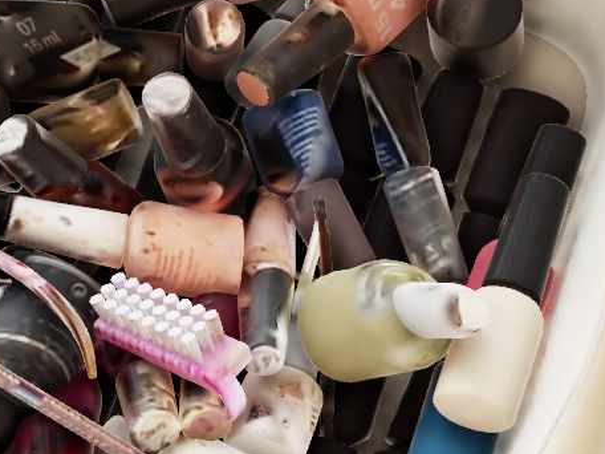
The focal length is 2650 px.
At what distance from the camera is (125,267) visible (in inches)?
30.62

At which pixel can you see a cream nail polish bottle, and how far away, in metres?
(487, 381), 0.732 metres

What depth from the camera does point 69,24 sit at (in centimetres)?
80.6

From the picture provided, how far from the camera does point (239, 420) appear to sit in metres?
0.756

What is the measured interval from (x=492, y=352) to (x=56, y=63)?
0.548ft

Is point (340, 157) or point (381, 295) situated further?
point (340, 157)

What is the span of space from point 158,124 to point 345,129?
0.249 feet

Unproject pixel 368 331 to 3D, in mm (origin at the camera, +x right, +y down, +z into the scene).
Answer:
(18, 29, 739)

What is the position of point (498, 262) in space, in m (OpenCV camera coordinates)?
(0.056, 0.010, 0.754)

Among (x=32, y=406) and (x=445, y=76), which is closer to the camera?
(x=32, y=406)

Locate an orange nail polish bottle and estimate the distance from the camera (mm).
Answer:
(155,238), 769 mm

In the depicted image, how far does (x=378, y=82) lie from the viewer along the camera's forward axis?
80.2 centimetres

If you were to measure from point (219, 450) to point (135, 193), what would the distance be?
0.091m

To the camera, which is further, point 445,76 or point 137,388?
point 445,76

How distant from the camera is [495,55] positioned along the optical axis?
807mm

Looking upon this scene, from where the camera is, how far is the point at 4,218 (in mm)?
772

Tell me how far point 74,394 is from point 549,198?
14.8cm

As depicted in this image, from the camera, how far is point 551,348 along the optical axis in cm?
73.3

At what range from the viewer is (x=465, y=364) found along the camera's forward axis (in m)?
0.736

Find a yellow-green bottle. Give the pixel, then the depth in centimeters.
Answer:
(356, 304), 74.1 centimeters
